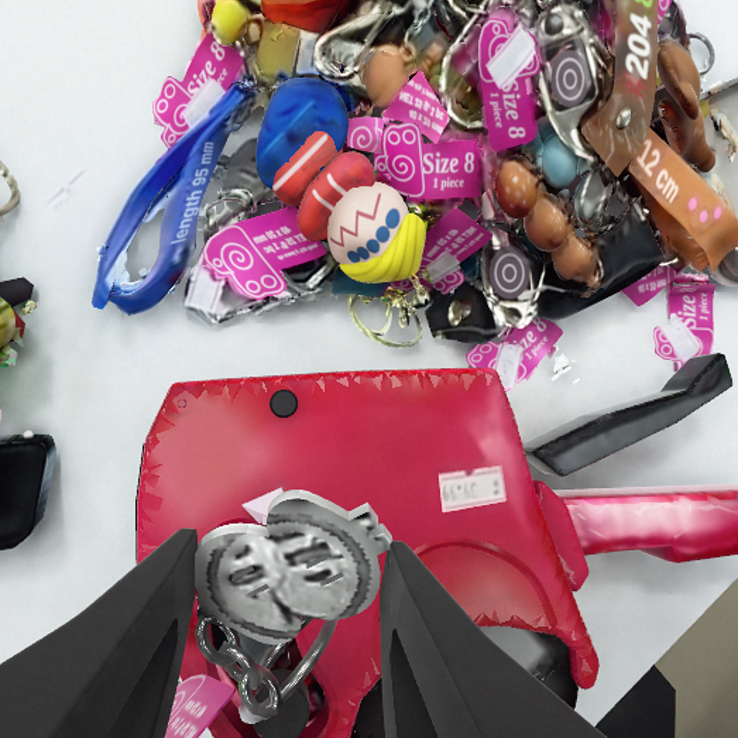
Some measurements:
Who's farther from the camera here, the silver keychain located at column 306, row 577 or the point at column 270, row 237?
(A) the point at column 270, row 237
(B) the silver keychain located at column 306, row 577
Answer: A
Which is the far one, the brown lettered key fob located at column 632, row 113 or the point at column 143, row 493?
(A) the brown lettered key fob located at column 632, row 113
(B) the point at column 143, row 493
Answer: A
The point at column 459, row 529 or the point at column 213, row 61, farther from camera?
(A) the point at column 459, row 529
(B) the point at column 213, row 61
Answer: B
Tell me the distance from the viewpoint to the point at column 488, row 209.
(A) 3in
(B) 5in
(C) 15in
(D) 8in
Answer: D
